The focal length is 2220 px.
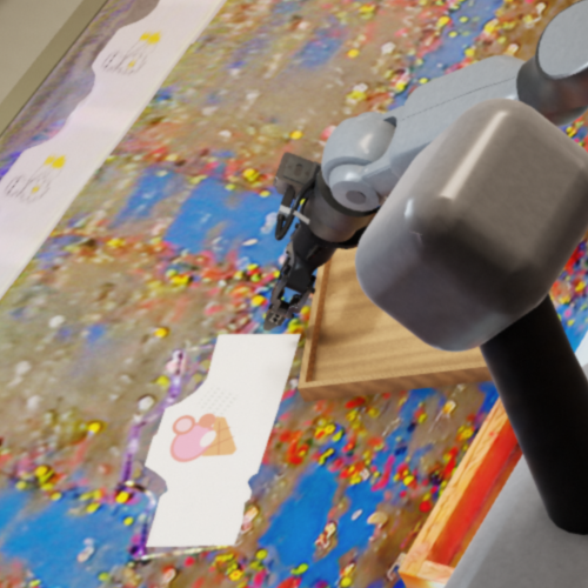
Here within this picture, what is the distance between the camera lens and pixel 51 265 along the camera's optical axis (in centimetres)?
286.0

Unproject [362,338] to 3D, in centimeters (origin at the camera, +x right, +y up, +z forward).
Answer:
(8.0, -5.1, 257.5)

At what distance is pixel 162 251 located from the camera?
110.43 inches

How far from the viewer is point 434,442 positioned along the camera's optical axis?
2444 millimetres

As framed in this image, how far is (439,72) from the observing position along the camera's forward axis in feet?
9.358

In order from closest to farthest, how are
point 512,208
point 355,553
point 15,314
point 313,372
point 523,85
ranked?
1. point 512,208
2. point 523,85
3. point 355,553
4. point 313,372
5. point 15,314

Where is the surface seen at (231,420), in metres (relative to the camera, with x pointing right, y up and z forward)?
(-0.073, -0.146, 2.569)

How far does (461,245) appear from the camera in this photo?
1.489 m

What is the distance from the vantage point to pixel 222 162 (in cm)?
287.9

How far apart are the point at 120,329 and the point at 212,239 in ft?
0.546

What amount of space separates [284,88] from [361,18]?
0.490 feet

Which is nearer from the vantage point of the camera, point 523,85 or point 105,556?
point 523,85

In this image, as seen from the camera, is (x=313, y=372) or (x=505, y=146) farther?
(x=313, y=372)

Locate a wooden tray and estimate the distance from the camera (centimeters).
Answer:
[366, 385], 251.2 centimeters

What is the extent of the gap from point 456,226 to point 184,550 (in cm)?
105.5

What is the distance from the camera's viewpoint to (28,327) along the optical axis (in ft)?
9.170

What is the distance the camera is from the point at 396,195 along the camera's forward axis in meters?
1.564

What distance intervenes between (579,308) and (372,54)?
57.7 cm
